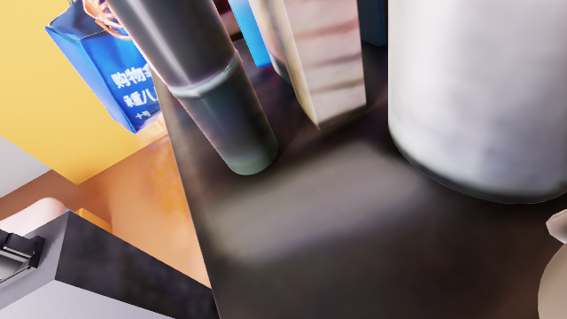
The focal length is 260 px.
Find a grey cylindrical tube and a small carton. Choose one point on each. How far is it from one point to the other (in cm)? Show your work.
Grey cylindrical tube: pixel (237, 132), depth ≈ 7.1 cm
Small carton: pixel (317, 25), depth ≈ 6.4 cm
Difference in the image plane ≈ 3.3 cm
Depth difference = 7.1 − 6.4 = 0.7 cm
Total distance = √(difference in the image plane² + depth difference²) = √(3.3² + 0.7²) = 3.4 cm
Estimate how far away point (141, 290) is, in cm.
55.8
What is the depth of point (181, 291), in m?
0.70
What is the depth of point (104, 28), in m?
0.50
